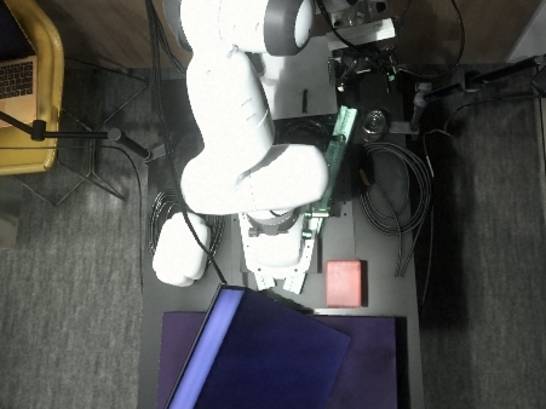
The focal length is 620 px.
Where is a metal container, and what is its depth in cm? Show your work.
Pixel: (379, 128)
Endpoints: (374, 108), (374, 141)
Size in pixels = 141 − 108 = 33 px
Physical size ≈ 7.7 cm
Distance = focal length × physical size / size in pixels = 620 × 7.7 / 33 = 144.7 cm
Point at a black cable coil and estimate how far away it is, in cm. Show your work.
Pixel: (420, 182)
Endpoints: (361, 208), (428, 208)
Size in pixels = 428 − 361 = 67 px
Physical size ≈ 14.6 cm
Distance = focal length × physical size / size in pixels = 620 × 14.6 / 67 = 135.1 cm
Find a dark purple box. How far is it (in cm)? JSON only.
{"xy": [351, 403], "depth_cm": 119.2}
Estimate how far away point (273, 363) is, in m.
1.218
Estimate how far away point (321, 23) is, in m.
2.071
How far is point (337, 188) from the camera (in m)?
1.420
